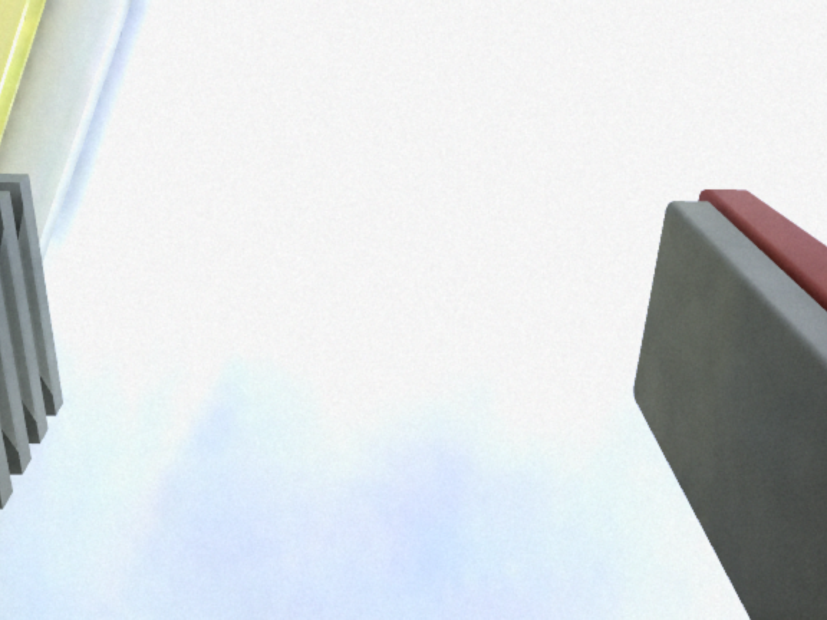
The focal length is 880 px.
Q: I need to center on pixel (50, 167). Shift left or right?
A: Pixel (50, 167) is positioned to the gripper's left.
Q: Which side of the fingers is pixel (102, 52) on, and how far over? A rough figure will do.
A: Seen from the wrist camera, pixel (102, 52) is offset from the fingertips by 0.05 m left.
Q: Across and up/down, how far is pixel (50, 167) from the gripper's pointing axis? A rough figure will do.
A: The sideways and vertical offset from the gripper's axis to pixel (50, 167) is 0.06 m left and 0.02 m down.
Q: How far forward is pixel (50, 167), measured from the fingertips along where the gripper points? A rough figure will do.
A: The forward offset of pixel (50, 167) from the gripper's fingertips along the gripper's pointing direction is 0.11 m.
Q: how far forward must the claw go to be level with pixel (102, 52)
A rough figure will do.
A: In the pointing direction, the distance still to close between the jaws and pixel (102, 52) is 0.12 m.
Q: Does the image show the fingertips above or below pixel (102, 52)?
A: The fingertips appear below pixel (102, 52) in the image.
